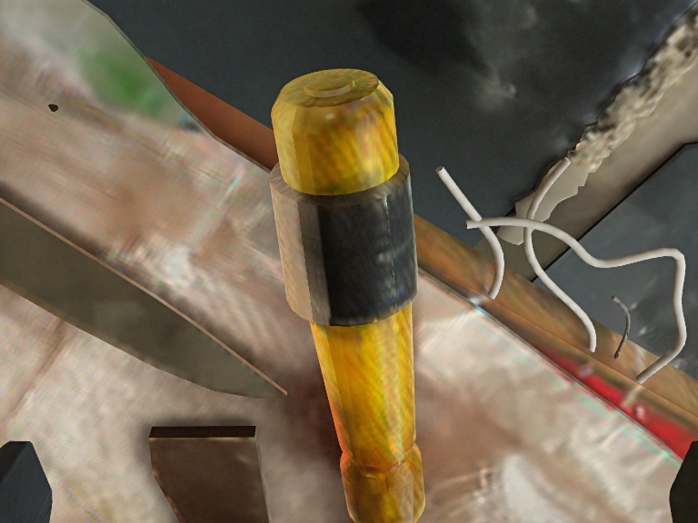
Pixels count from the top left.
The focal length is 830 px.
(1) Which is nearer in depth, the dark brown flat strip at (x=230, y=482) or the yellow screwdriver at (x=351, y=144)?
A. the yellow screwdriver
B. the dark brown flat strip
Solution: A. the yellow screwdriver
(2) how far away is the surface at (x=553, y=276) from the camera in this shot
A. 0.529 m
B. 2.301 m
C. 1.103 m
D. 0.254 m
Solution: A. 0.529 m
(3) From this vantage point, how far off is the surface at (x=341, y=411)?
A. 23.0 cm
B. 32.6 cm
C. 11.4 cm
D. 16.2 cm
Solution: D. 16.2 cm
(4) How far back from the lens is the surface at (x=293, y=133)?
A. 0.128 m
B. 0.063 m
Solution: A. 0.128 m
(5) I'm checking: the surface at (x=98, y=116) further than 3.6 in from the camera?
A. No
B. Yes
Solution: B. Yes
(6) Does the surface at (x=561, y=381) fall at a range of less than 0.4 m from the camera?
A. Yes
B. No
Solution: A. Yes
